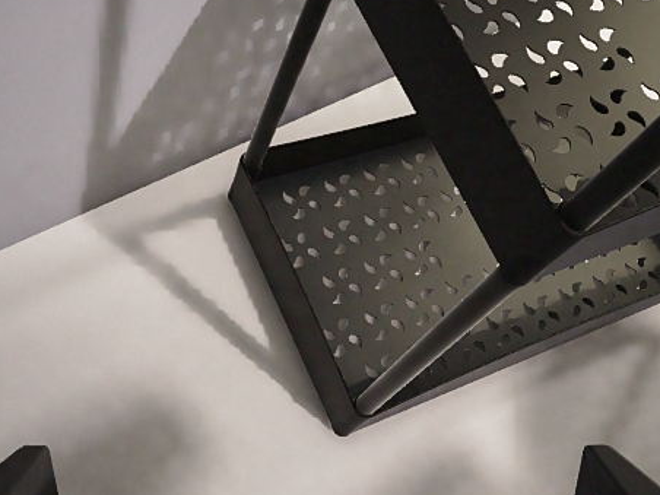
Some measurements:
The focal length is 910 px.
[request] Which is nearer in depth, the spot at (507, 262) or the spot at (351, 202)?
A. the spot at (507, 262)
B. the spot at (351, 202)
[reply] A. the spot at (507, 262)
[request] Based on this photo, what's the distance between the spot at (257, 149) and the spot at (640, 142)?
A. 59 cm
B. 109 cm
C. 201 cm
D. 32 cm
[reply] D. 32 cm
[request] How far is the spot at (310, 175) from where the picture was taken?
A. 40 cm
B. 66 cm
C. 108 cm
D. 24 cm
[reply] B. 66 cm
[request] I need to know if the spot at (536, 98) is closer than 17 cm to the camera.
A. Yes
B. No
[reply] B. No
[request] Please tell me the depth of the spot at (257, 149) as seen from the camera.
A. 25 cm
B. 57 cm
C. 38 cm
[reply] B. 57 cm
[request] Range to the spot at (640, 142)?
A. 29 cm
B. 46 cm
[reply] A. 29 cm
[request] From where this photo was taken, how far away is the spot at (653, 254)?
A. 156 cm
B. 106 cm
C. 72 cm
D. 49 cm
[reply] C. 72 cm
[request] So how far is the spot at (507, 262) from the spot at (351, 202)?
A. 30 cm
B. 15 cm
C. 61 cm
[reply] A. 30 cm
